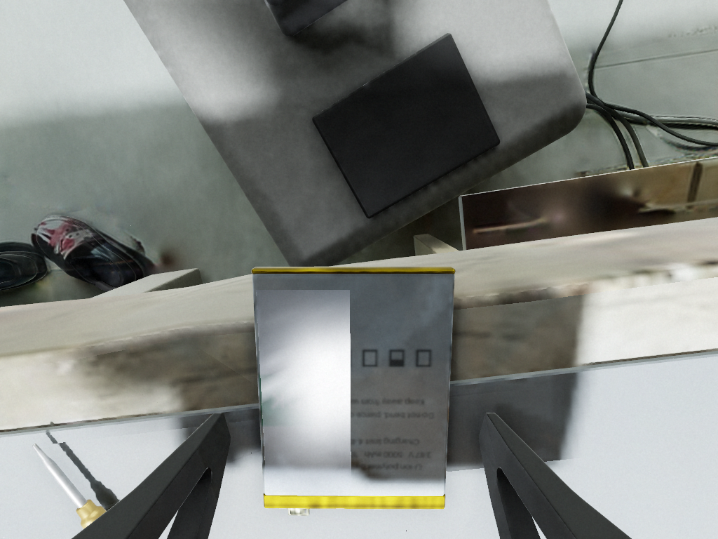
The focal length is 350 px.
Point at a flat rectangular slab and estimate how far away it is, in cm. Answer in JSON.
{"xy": [320, 401], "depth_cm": 11.7}
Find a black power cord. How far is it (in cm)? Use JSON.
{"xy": [634, 111], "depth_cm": 61.2}
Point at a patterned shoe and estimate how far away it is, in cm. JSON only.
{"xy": [106, 271], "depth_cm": 67.0}
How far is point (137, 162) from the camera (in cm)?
65.1
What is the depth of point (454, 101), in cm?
43.7
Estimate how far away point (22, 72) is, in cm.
61.9
